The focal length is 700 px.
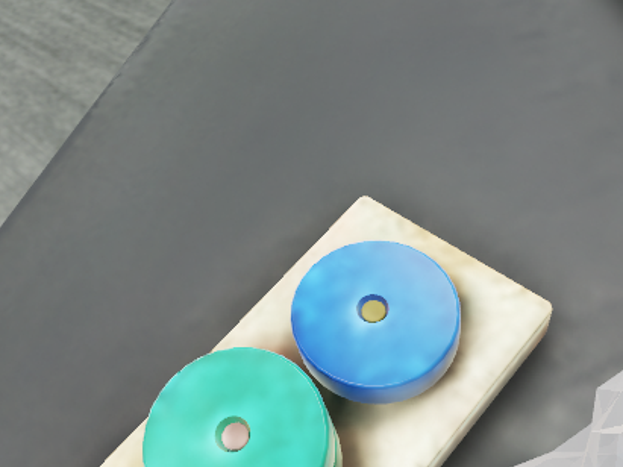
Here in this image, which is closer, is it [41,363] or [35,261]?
[41,363]

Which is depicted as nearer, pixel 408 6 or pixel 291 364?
pixel 291 364

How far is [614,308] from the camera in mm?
171

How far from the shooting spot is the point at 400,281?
15.7 cm

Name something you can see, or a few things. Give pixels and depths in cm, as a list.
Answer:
- green disc (197,463): 13.0 cm
- blue disc (323,314): 15.5 cm

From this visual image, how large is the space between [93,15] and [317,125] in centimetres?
101.4

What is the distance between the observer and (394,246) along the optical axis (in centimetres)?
16.2

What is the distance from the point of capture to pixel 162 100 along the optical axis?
0.237 meters

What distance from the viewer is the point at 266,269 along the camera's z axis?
192 millimetres

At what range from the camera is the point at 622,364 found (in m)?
0.164

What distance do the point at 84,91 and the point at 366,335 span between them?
0.958m

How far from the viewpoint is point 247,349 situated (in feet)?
0.465

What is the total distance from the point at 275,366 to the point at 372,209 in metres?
0.058

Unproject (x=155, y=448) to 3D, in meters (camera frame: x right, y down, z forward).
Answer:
(-0.030, 0.041, 0.133)

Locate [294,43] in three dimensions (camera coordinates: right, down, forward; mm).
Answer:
(-6, -67, 243)

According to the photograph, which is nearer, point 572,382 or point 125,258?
point 572,382

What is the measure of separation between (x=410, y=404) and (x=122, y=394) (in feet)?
0.244

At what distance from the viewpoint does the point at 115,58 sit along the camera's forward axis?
3.413 feet
